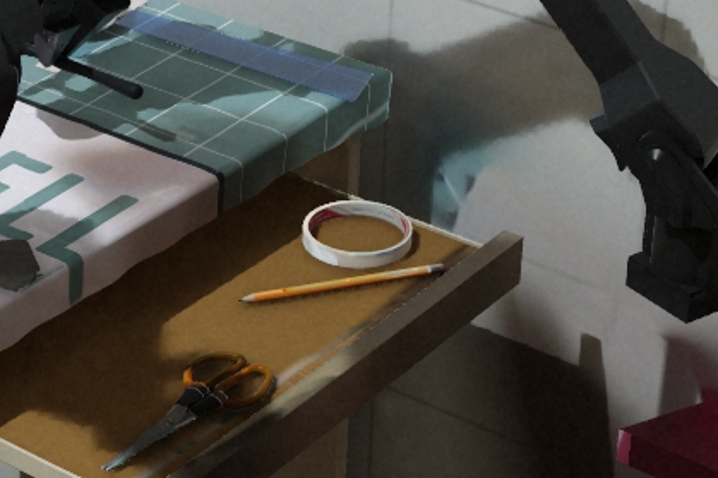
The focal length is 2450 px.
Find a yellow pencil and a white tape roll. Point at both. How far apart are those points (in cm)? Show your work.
Yellow pencil: at (321, 290), depth ≈ 185.7 cm
White tape roll: at (333, 208), depth ≈ 195.6 cm
Gap across the image ≈ 6.2 cm
Depth gap = 195.6 - 185.7 = 9.9 cm
Straight-line distance = √(gap across the image² + depth gap²) = √(6.2² + 9.9²) = 11.7 cm
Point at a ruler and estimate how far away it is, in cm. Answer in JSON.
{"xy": [256, 55], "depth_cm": 201.7}
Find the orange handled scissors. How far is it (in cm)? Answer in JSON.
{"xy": [232, 377], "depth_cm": 174.5}
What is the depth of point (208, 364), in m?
1.78
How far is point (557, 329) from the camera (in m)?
2.06
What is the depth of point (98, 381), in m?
1.75
